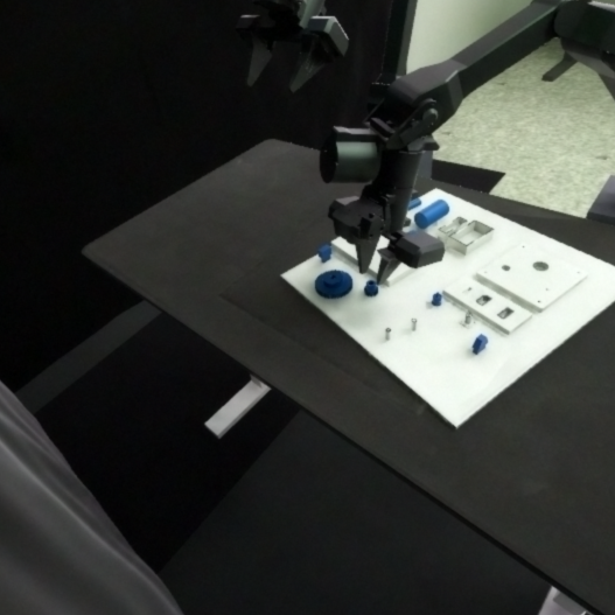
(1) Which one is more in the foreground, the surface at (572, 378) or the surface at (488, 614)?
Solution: surface at (572, 378)
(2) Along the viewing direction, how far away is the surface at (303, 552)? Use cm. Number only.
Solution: 115.1
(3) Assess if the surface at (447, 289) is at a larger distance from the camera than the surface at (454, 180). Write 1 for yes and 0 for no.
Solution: 0
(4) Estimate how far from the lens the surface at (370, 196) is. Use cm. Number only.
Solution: 61.9
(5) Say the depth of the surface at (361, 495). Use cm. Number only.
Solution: 124.0
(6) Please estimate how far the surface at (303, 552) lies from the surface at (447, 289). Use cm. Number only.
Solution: 83.0
